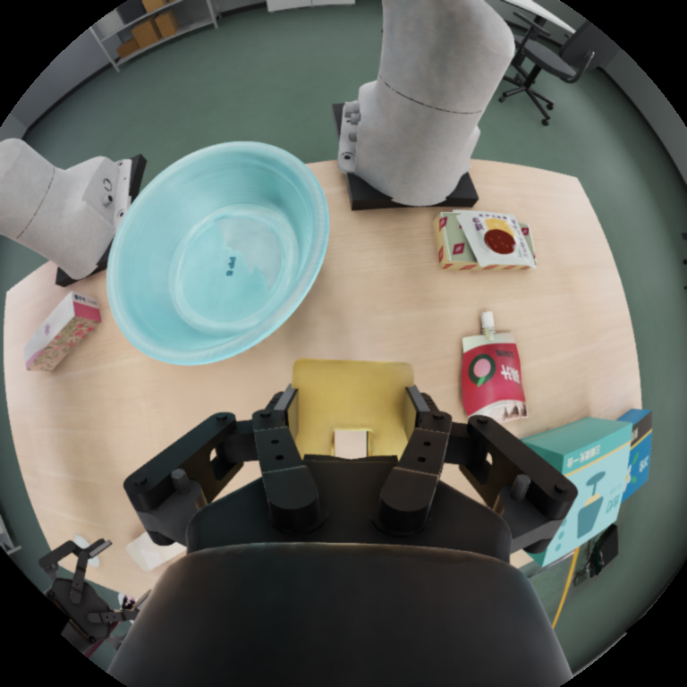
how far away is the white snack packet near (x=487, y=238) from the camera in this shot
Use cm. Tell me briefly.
About 28.8 cm from the camera.
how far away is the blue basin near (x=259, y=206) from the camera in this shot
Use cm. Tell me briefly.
About 31.4 cm from the camera.
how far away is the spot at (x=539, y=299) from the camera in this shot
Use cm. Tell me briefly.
About 32.0 cm from the camera.
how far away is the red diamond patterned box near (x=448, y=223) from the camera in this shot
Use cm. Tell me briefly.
About 30.0 cm from the camera.
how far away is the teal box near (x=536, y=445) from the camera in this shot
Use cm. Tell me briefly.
About 25.8 cm from the camera.
